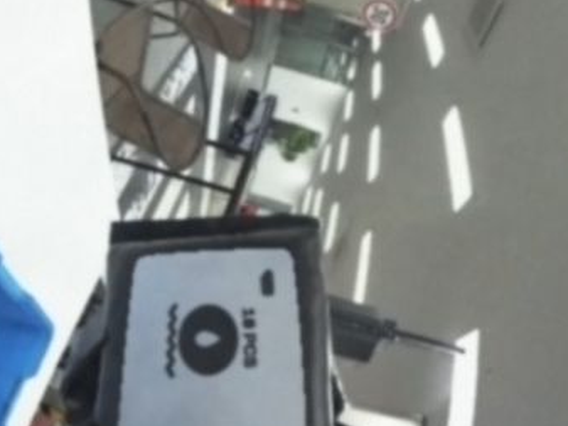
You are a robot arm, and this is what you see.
Of point (x=12, y=308) and the chair at pixel (x=127, y=54), the more remote from the camera is the chair at pixel (x=127, y=54).
Looking at point (x=56, y=211) and point (x=192, y=411), what sits nearer the lens is point (x=192, y=411).
From the camera's viewpoint, the farther of point (x=69, y=169) and point (x=108, y=332) is point (x=69, y=169).
From the chair at pixel (x=127, y=54) to point (x=69, y=169) it is 97.7 cm.
The distance separating point (x=91, y=340) and point (x=192, y=411) is roughly 5.0 cm.
